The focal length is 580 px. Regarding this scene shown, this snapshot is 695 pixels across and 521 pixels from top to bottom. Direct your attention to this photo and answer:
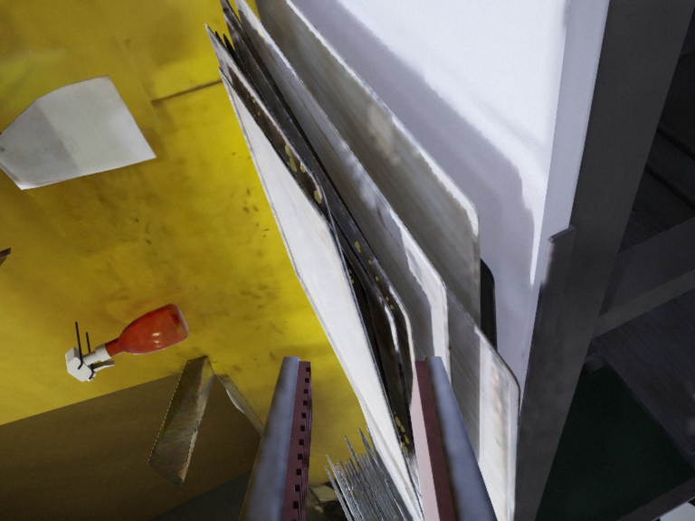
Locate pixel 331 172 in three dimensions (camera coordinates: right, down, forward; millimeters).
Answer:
(-13, -70, 460)

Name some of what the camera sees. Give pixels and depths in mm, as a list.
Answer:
- red spray bottle (156, 327): 1028 mm
- baking tray (299, 212): 472 mm

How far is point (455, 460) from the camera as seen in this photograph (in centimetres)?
12.1

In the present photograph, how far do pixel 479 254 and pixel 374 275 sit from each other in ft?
0.401

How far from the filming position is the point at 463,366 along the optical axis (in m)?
0.384

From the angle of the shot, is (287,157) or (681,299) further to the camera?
(681,299)

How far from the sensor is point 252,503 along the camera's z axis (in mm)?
112

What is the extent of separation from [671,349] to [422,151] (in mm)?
598

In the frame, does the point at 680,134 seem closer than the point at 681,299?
No

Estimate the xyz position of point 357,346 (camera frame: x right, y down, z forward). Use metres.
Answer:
(0.008, 0.070, 0.468)

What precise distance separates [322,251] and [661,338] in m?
0.542

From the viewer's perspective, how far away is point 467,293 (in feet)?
1.124

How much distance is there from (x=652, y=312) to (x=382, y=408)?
45.5 cm

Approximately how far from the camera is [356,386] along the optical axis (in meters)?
0.635

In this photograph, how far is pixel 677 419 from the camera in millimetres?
796

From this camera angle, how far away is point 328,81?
45.4 centimetres

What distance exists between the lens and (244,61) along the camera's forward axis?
63.2 cm

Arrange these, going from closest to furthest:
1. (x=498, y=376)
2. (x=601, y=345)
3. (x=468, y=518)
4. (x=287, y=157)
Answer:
(x=468, y=518)
(x=498, y=376)
(x=287, y=157)
(x=601, y=345)
